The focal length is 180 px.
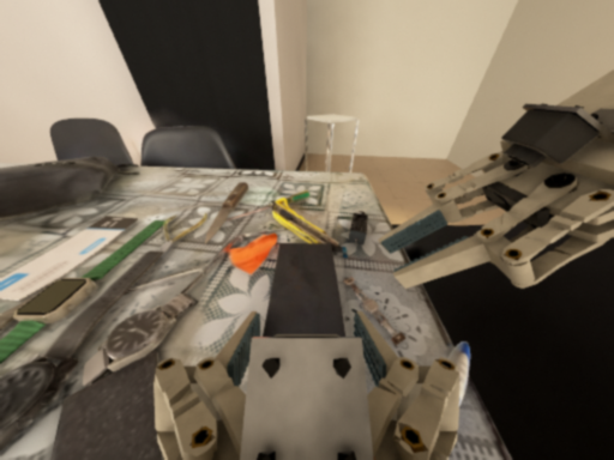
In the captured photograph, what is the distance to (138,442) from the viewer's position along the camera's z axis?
4.79 inches

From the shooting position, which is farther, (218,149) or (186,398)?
(218,149)

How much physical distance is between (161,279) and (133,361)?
91 mm

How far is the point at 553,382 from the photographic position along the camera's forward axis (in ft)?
1.22

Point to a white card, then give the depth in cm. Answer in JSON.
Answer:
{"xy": [16, 291], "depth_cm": 21.0}

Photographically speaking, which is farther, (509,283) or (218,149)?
(218,149)

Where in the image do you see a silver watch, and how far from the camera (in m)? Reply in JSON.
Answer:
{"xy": [144, 333], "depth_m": 0.163}

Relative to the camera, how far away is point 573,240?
105 mm

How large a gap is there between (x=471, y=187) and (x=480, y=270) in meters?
0.50

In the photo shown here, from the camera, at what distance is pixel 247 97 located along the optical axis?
1597 millimetres

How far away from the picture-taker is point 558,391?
0.36m

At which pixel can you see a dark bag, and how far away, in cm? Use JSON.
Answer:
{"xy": [84, 175], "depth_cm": 35.4}

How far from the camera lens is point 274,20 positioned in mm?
1309

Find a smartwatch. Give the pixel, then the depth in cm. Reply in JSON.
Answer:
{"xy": [66, 300], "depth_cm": 19.4}

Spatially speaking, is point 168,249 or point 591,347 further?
point 591,347

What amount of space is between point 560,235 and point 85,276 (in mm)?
427

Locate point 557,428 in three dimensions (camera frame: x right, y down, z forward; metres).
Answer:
(0.468, 0.371, 0.343)

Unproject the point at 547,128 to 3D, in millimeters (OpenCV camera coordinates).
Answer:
(121, -51, 93)

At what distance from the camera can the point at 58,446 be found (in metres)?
0.12

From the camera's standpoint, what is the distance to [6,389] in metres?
0.14

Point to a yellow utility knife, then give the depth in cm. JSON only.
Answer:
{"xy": [299, 225], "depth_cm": 30.4}

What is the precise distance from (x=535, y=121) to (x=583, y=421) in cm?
58.9

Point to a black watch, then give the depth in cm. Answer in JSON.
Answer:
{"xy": [30, 401], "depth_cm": 13.0}
